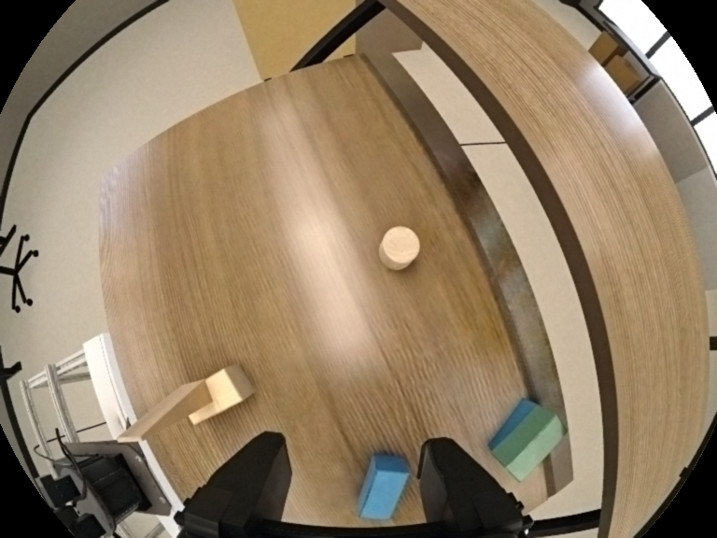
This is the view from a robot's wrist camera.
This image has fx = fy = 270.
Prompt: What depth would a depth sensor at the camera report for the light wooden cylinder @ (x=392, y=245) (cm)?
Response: The camera is 20.4 cm from the light wooden cylinder @ (x=392, y=245).

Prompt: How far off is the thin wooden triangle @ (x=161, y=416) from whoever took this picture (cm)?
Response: The camera is 11.9 cm from the thin wooden triangle @ (x=161, y=416).

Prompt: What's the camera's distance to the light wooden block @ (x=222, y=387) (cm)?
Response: Its depth is about 18.4 cm.

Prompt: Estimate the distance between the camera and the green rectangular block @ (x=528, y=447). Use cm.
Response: Estimated at 15.0 cm.

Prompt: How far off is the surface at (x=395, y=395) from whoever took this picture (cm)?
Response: Approximately 21.4 cm.

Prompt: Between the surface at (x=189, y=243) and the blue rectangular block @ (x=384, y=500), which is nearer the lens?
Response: The nearer one is the blue rectangular block @ (x=384, y=500).

